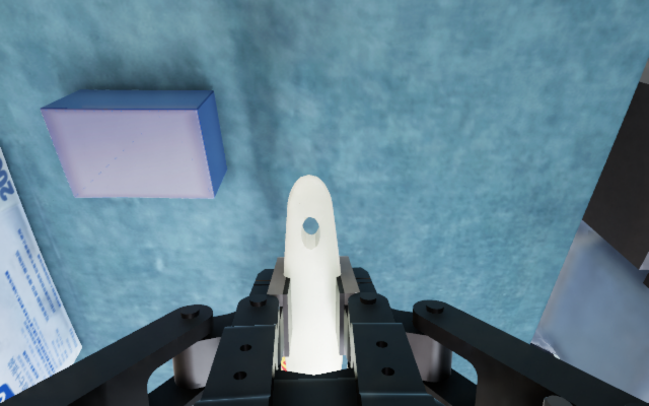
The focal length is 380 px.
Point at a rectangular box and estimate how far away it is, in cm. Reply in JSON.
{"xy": [88, 127], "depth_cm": 20.1}
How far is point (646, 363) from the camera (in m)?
0.385
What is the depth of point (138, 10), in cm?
21.0
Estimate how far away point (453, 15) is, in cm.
21.6
